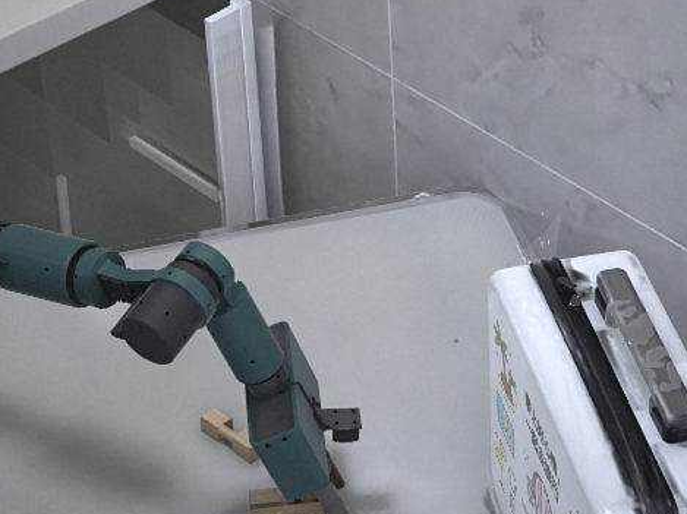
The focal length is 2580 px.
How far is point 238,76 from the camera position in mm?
2971

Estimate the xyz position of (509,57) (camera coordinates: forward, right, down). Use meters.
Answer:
(2.602, 0.167, -0.201)

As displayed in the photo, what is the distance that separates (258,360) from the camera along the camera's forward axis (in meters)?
2.22

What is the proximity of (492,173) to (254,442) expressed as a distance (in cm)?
61.0

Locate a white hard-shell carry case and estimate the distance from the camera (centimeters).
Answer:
(591,488), 196.8 centimeters

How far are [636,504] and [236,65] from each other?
3.756 ft

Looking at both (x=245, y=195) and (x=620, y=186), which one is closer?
(x=620, y=186)

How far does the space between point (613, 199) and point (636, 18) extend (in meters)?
0.23

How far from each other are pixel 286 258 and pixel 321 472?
0.47 m

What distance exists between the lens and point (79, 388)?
251.0cm

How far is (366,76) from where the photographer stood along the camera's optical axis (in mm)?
2816

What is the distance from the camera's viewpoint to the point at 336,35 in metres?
2.83

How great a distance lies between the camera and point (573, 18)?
8.184 ft

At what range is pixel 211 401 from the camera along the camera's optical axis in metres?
2.48

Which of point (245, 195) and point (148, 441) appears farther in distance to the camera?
point (245, 195)

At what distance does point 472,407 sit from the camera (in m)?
2.46

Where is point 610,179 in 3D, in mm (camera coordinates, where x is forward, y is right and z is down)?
(2561, 265, -77)
